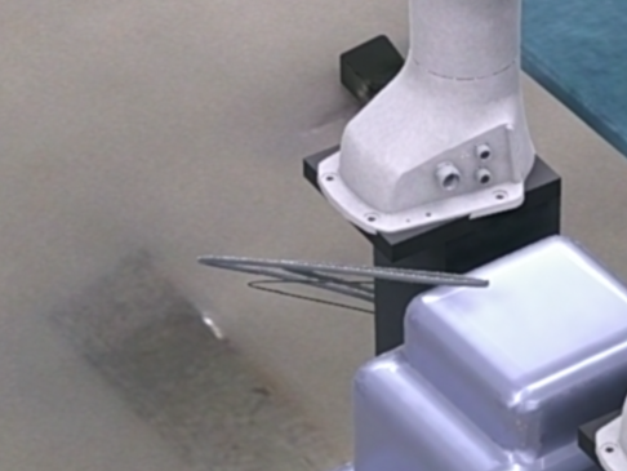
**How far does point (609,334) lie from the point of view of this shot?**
about 4.25 m

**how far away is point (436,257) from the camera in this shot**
about 4.48 m

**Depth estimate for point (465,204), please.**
about 4.43 m

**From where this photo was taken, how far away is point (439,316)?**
about 4.29 m

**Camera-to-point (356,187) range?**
about 4.43 m

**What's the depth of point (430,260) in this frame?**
about 4.49 m

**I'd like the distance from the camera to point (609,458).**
about 4.12 m

